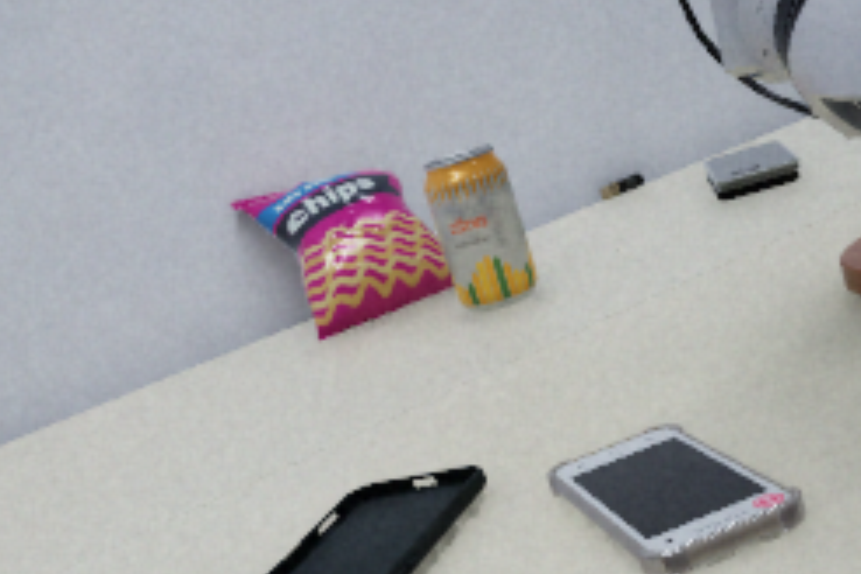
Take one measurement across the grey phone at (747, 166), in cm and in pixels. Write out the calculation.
Real size ≈ 7.5 cm
Endpoints: (711, 177), (791, 154)
Apparent size = √((791 − 711)² + (177 − 154)²) = 83 px
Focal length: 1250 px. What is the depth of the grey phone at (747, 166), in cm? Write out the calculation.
Depth = focal length × real size ÷ apparent size = 1250 × 7.5 ÷ 83 = 113.0 cm
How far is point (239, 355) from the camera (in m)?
1.083
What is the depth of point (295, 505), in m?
0.647
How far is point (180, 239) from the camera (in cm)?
107.8
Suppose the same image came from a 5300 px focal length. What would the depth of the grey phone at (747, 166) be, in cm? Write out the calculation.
Depth = focal length × real size ÷ apparent size = 5300 × 7.5 ÷ 83 = 478.9 cm
